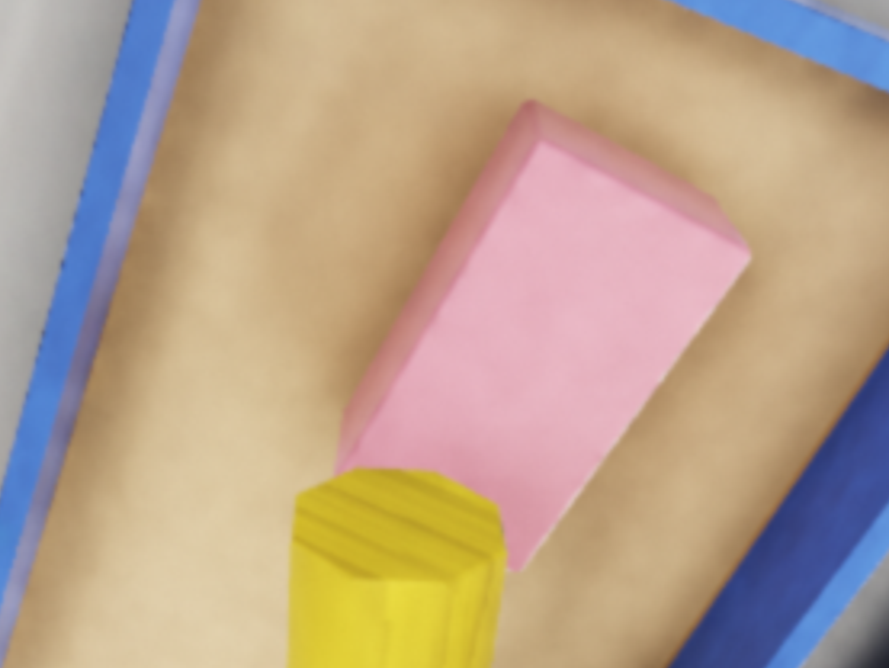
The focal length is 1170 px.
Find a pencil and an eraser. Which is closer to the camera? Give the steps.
Pencil: at (405, 618), depth ≈ 6.8 cm
Eraser: at (556, 207), depth ≈ 9.2 cm
Comparison: 6.8 < 9.2
Answer: pencil
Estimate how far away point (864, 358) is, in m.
0.11
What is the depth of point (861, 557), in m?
0.10
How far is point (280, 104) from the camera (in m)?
0.10
